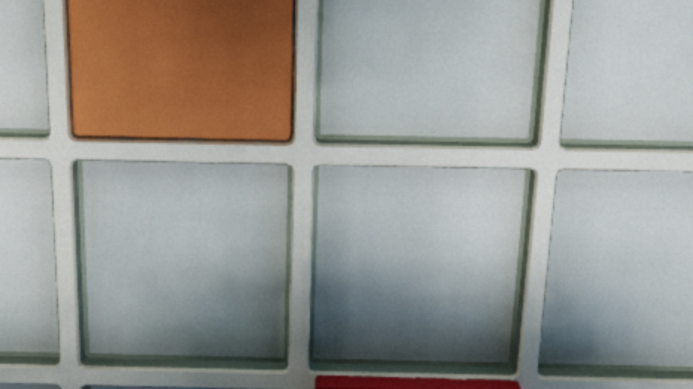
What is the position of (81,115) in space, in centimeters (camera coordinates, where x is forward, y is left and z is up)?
(11.3, 3.1, 0.9)

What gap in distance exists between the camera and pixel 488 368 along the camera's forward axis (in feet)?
0.412

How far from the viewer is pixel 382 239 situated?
0.122m

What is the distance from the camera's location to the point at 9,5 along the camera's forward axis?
113mm

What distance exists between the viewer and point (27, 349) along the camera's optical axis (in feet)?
0.407

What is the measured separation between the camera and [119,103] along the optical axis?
0.372ft

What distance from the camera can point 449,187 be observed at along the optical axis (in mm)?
120

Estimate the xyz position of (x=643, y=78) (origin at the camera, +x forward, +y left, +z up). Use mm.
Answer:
(118, -35, 14)

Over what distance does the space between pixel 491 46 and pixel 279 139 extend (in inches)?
1.07

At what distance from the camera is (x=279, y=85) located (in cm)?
11.3

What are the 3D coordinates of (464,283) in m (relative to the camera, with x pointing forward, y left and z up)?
(0.124, -0.015, -0.011)

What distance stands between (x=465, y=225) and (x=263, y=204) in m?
0.025

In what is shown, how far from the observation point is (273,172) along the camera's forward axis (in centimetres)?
11.9

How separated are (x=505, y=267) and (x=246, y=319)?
0.110 ft

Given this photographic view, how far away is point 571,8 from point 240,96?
3.9 cm

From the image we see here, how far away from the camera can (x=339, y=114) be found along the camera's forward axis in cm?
11.8

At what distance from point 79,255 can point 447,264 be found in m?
0.046

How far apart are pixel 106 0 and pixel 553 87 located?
0.052 meters
